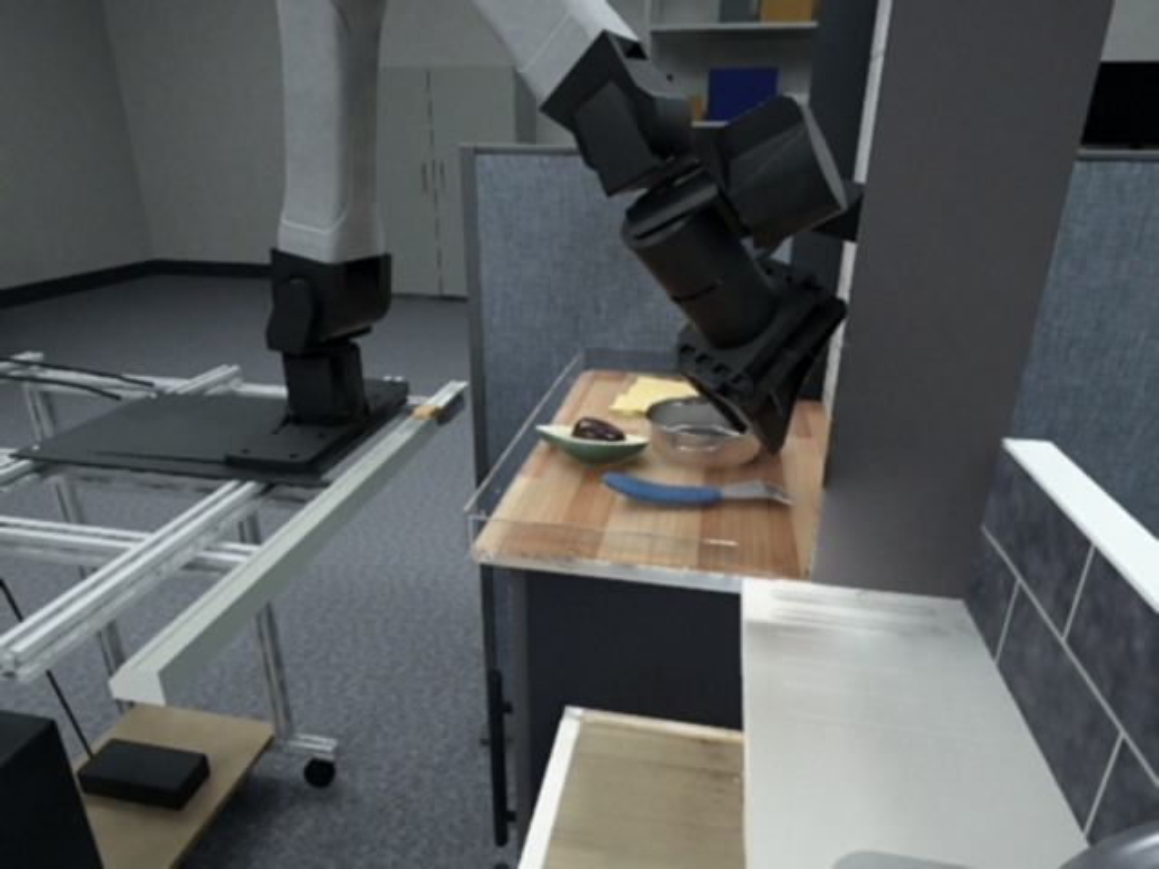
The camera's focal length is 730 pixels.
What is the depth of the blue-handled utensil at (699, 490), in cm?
52.0
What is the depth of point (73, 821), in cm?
68.3
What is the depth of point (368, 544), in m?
1.628
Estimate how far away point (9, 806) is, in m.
0.617
